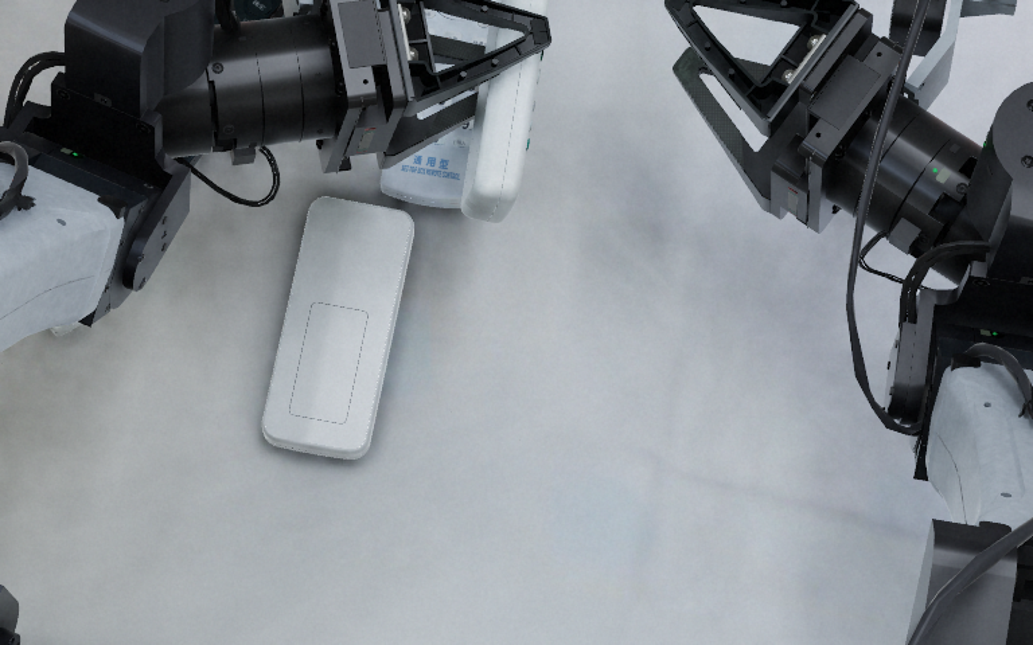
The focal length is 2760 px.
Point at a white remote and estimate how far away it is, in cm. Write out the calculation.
Pixel: (510, 126)
Edge pixels: (487, 221), (511, 67)
Apparent span = √((511 − 487)² + (221 − 67)²) = 156 px
True span ≈ 7.2 cm
Depth = focal length × true span / apparent span = 2760 × 7.2 / 156 = 127.4 cm
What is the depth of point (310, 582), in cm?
137.2
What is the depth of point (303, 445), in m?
1.374
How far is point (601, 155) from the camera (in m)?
1.435
